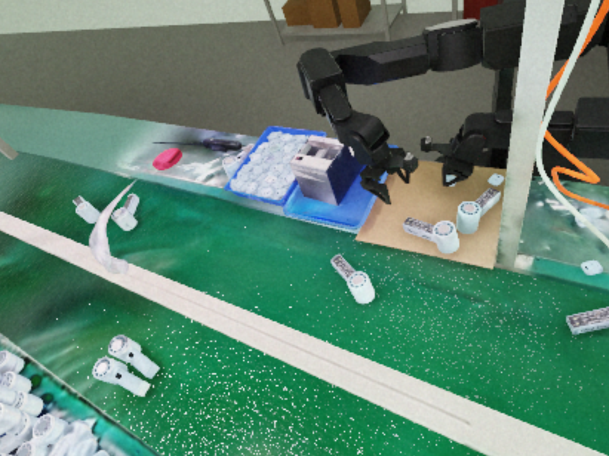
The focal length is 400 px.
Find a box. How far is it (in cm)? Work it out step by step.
Location: (325, 166)
Opposite edges: (297, 152), (350, 186)
Size in the image = √((350 - 297)² + (186 - 152)²) = 63 px
Physical size ≈ 18.4 cm
Distance = focal length × physical size / size in the image = 400 × 18.4 / 63 = 116.8 cm
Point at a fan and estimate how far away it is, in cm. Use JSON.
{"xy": [114, 373], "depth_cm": 98.0}
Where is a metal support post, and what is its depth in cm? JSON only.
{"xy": [534, 77], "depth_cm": 54.6}
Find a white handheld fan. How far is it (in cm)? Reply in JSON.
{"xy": [357, 280], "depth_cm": 93.8}
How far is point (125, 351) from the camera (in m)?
1.00
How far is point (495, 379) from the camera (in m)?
0.80
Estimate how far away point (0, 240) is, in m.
1.54
